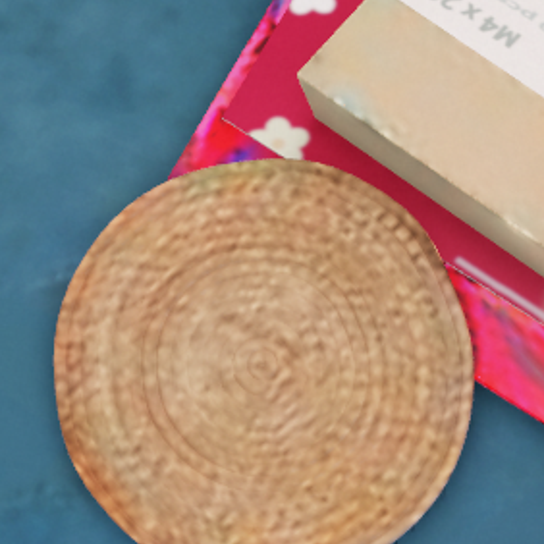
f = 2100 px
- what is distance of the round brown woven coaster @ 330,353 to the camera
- Approximately 0.766 meters
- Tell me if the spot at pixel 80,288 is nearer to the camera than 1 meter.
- Yep
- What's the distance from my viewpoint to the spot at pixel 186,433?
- Approximately 0.770 meters
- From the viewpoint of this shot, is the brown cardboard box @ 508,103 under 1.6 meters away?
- Yep
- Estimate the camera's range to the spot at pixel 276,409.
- Approximately 0.766 meters
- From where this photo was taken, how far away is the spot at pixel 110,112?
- Approximately 0.806 meters
